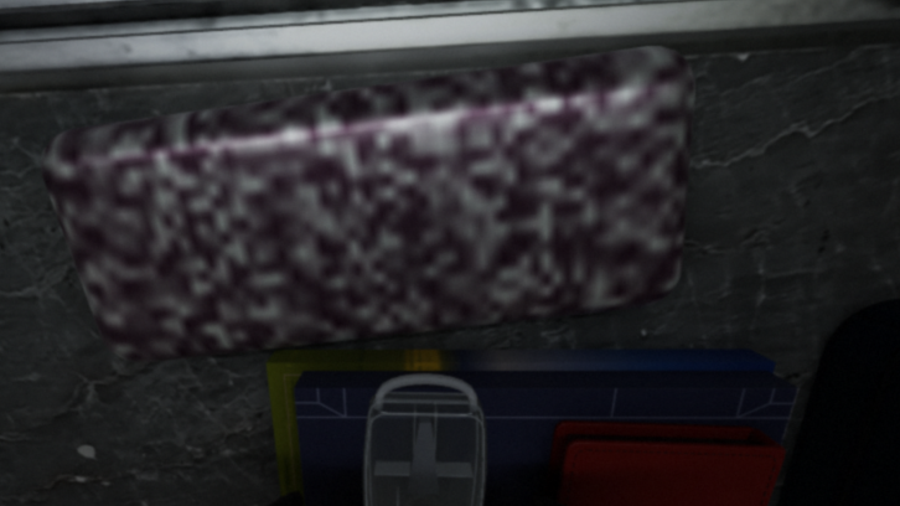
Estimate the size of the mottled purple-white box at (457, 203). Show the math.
Physical size ≈ 18.6 cm
Opposite edges: (72, 258), (689, 170)
Size in the image = √((689 − 72)² + (258 − 170)²) = 623 px
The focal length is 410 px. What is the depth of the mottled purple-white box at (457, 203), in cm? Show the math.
Distance = focal length × physical size / size in the image = 410 × 18.6 / 623 = 12.2 cm
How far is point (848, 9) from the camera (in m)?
0.137
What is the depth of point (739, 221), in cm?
15.8
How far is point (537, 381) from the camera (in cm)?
15.4
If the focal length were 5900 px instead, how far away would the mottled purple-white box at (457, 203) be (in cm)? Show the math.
Distance = focal length × physical size / size in the image = 5900 × 18.6 / 623 = 176.1 cm
